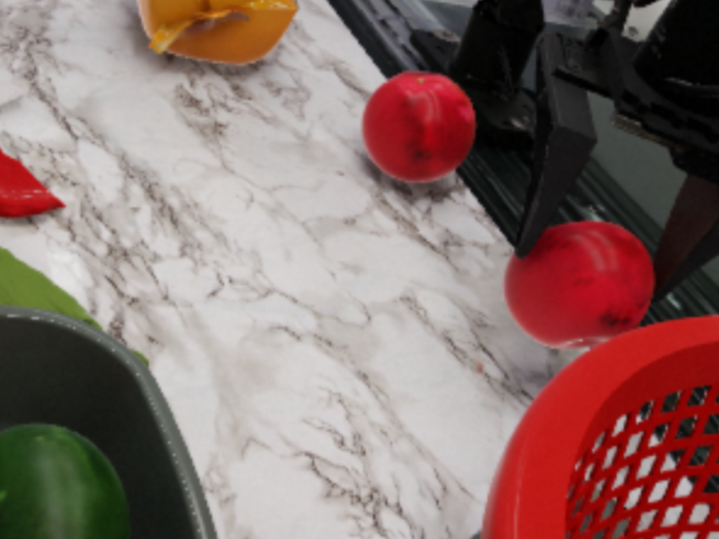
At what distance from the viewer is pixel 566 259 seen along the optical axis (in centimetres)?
58.2

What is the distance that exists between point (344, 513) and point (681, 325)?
0.268 m

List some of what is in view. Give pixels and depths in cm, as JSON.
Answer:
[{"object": "green oval fruit", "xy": [6, 515], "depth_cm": 35.8}, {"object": "red apple", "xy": [598, 284], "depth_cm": 57.7}]

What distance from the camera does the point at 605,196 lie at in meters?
0.905

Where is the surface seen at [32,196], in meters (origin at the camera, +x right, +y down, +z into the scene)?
(-0.192, -0.043, 0.621)

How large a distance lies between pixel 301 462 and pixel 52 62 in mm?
435

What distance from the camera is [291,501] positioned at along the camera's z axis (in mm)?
496

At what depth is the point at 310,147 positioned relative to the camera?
0.822 meters

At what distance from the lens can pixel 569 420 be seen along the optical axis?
8.55 inches

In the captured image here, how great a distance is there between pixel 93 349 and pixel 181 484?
8.5 centimetres

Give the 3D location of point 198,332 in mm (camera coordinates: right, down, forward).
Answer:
(-88, 35, 582)

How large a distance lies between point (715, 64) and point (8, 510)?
1.292 feet

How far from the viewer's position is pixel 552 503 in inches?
7.65

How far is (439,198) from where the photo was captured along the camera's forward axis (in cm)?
81.5

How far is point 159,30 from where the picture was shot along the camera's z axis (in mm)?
834
